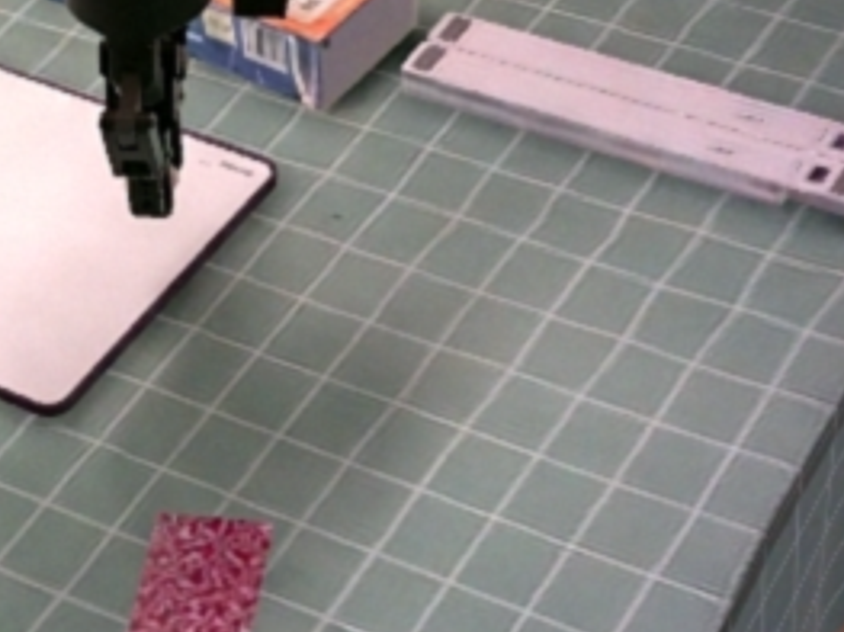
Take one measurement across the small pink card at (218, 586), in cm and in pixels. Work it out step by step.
Actual span ≈ 5.7 cm
Edges: (144, 571), (259, 595)
Span in pixels = √((259 − 144)² + (595 − 571)²) = 117 px
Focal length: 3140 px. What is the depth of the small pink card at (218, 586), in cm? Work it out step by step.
Distance = focal length × actual span / span in pixels = 3140 × 5.7 / 117 = 153.0 cm
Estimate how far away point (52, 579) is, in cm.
150.1
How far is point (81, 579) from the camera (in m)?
1.500
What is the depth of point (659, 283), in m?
1.624
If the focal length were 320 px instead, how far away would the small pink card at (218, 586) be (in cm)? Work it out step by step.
Distance = focal length × actual span / span in pixels = 320 × 5.7 / 117 = 15.6 cm
